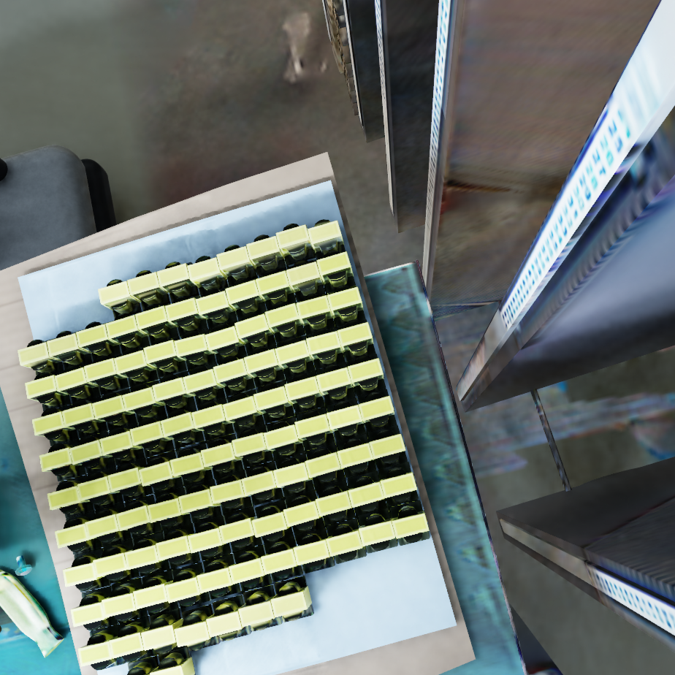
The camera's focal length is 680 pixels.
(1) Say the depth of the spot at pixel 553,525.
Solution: 0.623 m, roughly.
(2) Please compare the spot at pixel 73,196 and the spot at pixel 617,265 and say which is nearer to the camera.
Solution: The closer one is the spot at pixel 617,265.
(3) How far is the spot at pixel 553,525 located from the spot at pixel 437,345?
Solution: Approximately 0.286 m.
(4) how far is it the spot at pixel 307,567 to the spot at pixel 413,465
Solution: Estimated: 0.090 m.
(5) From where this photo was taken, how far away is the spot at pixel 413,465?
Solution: Roughly 0.423 m.
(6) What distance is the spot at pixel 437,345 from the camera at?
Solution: It's about 0.438 m away.
